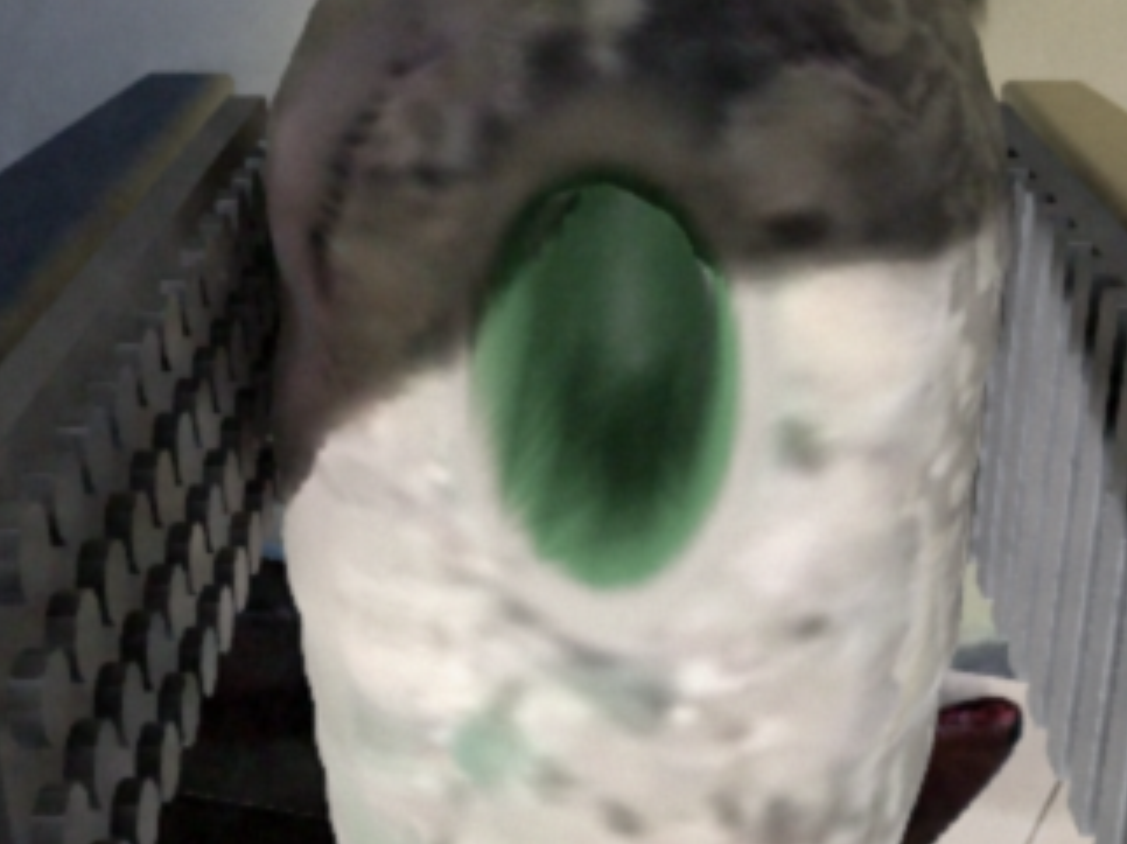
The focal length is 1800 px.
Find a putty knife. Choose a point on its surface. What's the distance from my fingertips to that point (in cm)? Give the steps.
Where the fingertips would meet: pixel (621, 286), depth ≈ 10.5 cm
Putty knife: pixel (575, 323), depth ≈ 9.1 cm
Forward = object depth - fingertip depth = 9.1 - 10.5 = -1.4 cm
Right of the fingertips ≈ -0.2 cm
Down from the fingertips ≈ 0.4 cm
Straight-line distance = √(forward² + right² + down²) = √((-1.4)² + (-0.2)² + 0.4²) = 1.5 cm
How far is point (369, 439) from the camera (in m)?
0.09
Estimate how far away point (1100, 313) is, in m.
0.07
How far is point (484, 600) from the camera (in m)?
0.09
